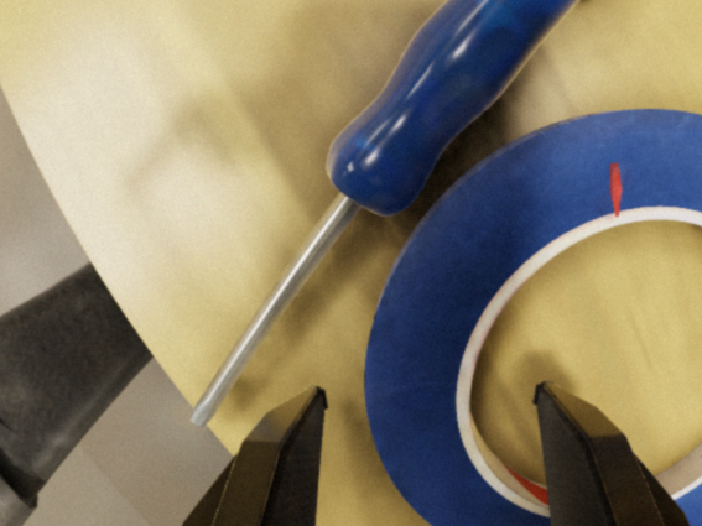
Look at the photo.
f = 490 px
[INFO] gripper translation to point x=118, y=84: Left by 69 millimeters, up by 69 millimeters, forward by 22 millimeters
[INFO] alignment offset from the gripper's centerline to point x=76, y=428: Left by 159 millimeters, down by 71 millimeters
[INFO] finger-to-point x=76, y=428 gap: 181 millimeters
